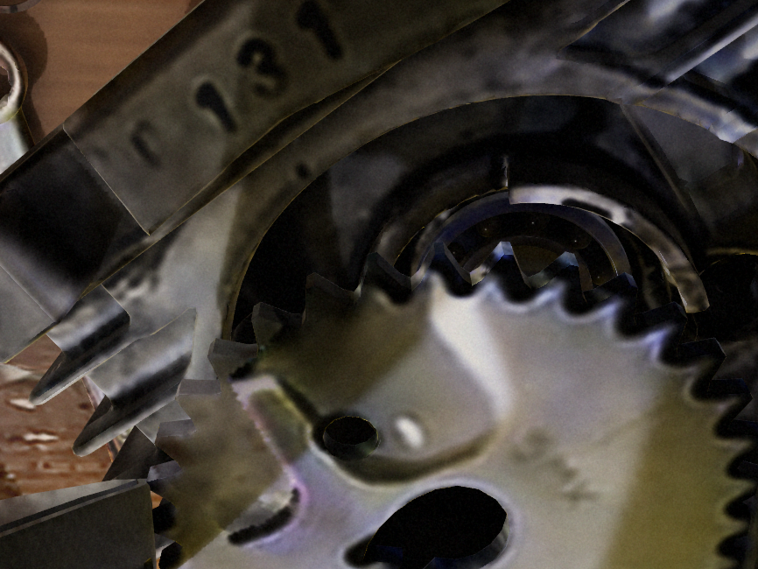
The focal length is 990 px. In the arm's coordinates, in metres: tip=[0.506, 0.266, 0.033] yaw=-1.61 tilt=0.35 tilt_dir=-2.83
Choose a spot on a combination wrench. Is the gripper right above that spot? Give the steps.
Combination wrench: pixel (0, 143)
Spot straight below the gripper: (387, 294)
Offset right in the image ≈ -0.080 m
Offset up in the image ≈ -0.012 m (as if seen from straight overhead; perspective puts the point's pixel above the landing spot)
Image right, in the arm's axes = (cos(yaw), sin(yaw)) = (cos(-1.61), sin(-1.61)) = (-0.039, -0.999)
Image up, in the arm's axes = (-sin(yaw), cos(yaw)) = (0.999, -0.039)
Move = offset right × image right + offset up × image up = -0.080 × (-0.039, -0.999) + (-0.012) × (0.999, -0.039) = (-0.009, 0.080) m
Target = tip + move = (0.506, 0.266) + (-0.009, 0.080) = (0.497, 0.346) m
Distance to move = √((-0.009)² + 0.080²) = 0.081 m
Lined up (within 0.02 m)? 0.081 ≥ 0.02, so no
